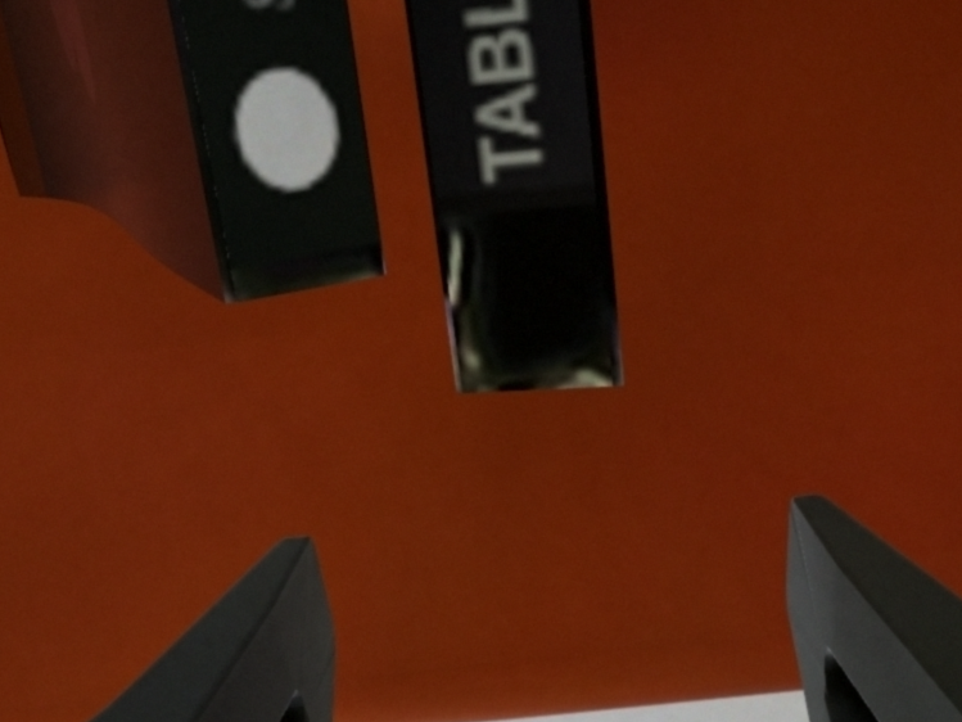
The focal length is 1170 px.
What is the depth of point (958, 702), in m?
0.070
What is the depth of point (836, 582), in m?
0.093
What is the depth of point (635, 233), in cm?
30.6
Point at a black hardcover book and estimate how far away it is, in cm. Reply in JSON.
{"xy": [513, 109], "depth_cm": 11.9}
